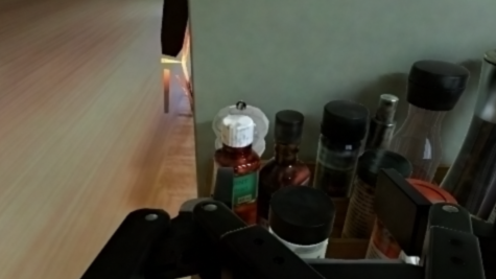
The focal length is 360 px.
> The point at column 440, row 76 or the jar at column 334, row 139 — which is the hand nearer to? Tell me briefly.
The jar at column 334, row 139.
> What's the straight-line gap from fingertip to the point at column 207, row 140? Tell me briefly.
Estimated at 28.9 cm.
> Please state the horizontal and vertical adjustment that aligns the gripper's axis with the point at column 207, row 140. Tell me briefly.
Move 6.5 cm left and 6.6 cm down.
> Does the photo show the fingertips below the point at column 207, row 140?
Yes.
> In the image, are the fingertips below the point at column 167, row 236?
No.
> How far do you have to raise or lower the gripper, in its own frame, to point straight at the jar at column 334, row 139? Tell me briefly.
Move the gripper 3.9 cm down.
